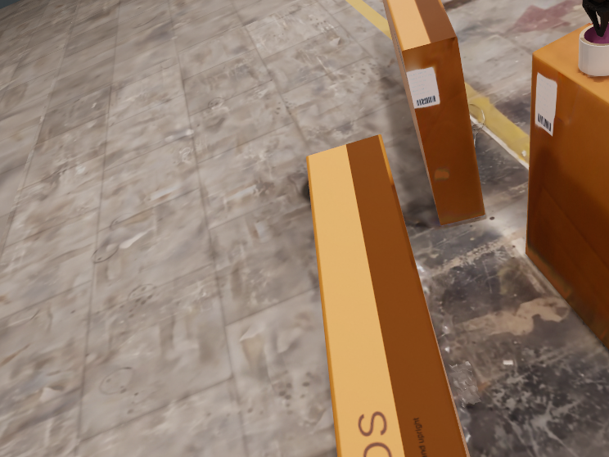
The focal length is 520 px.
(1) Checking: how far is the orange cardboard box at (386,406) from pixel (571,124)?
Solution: ~0.85 m
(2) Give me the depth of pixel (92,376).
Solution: Depth: 1.98 m.
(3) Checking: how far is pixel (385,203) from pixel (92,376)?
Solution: They're about 1.48 m apart.
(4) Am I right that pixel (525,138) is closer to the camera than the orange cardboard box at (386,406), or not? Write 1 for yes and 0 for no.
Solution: 0
